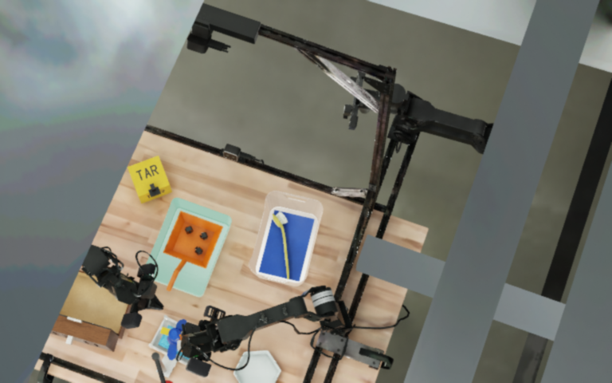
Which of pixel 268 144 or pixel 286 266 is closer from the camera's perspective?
pixel 286 266

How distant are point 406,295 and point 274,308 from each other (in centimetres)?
138.5

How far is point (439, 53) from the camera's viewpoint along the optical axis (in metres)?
5.116

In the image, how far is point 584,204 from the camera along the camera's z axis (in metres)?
4.952

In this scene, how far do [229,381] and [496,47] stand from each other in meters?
1.827

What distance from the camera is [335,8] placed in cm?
516.7

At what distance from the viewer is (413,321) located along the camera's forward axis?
4838mm

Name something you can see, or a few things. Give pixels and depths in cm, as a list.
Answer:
- yellow dish brush (279, 222): 403.1 cm
- clear plastic bin (276, 200): 404.6 cm
- orange square container (178, 244): 405.0 cm
- yellow box (157, 183): 403.0 cm

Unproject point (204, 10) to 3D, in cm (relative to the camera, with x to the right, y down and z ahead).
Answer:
(-22.3, -39.5, 306.7)

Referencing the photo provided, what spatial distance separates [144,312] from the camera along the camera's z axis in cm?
400.0

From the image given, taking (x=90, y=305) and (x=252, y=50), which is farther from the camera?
(x=252, y=50)

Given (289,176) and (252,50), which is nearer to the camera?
(289,176)

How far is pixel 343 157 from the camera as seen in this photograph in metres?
5.005

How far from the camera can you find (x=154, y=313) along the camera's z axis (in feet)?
13.122

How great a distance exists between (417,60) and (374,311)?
1.397 metres

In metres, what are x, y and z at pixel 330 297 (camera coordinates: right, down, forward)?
(0.062, 0.271, 3.591)

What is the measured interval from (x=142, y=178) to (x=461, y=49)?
62.11 inches

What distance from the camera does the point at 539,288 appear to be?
15.974ft
